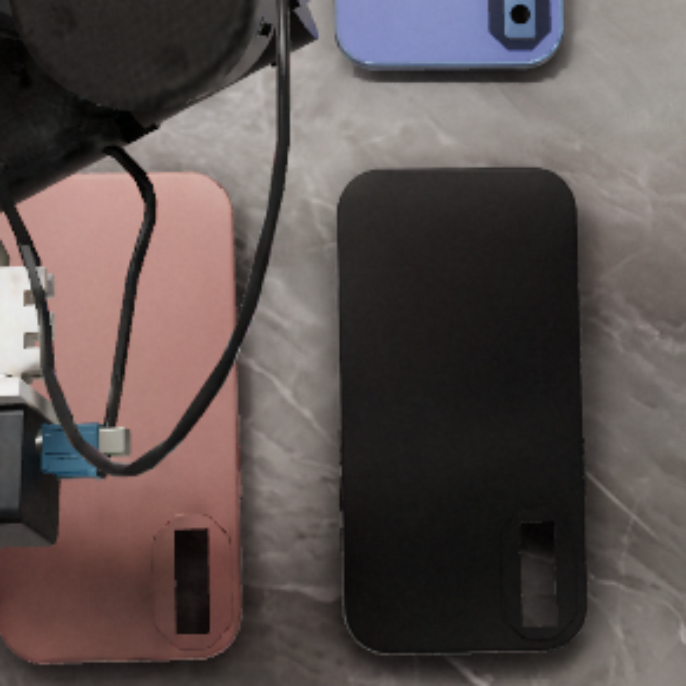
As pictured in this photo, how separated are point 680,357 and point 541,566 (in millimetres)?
79

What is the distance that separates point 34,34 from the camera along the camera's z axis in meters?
0.858

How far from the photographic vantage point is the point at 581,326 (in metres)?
1.153

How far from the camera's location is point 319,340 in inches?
45.27

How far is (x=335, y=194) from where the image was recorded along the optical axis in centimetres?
115.5

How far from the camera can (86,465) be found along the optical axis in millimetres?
919

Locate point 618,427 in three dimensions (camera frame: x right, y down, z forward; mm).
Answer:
(86, 27, 1149)

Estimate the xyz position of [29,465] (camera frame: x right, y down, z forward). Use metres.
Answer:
(-0.078, 0.030, 0.916)

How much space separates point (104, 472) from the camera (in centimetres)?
87.5

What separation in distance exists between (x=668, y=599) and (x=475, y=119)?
162 millimetres

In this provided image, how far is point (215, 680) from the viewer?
3.731 feet

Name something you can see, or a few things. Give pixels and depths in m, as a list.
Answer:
- black phone case [465,276]: 1.142 m

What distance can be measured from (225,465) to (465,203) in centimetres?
11.0

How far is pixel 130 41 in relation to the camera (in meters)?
0.856
